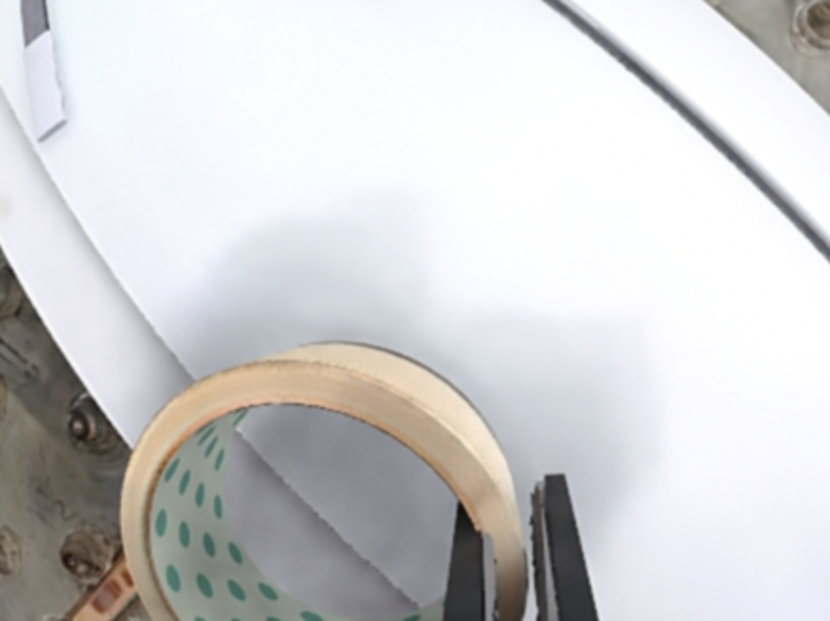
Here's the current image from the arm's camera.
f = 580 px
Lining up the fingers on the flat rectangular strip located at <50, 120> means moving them 202 mm to the left and 57 mm up.
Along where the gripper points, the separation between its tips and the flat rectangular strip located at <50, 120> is 131 mm.
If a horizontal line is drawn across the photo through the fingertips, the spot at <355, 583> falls below it.
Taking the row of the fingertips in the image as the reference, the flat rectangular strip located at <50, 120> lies above it.
